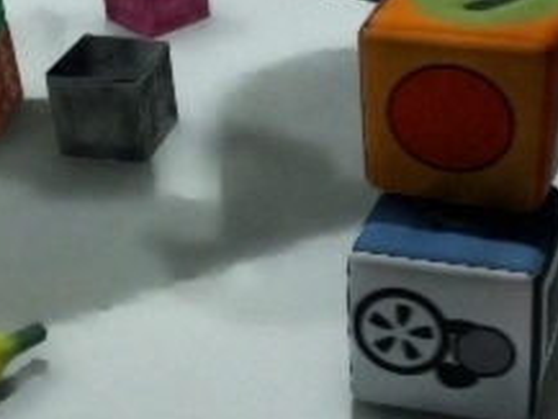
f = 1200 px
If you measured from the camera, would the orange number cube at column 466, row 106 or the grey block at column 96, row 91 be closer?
the orange number cube

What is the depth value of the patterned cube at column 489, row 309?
approximately 46.1 cm

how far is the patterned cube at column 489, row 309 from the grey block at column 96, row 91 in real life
approximately 30.8 cm

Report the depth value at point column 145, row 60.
approximately 69.5 cm

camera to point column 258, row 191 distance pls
approximately 66.6 cm

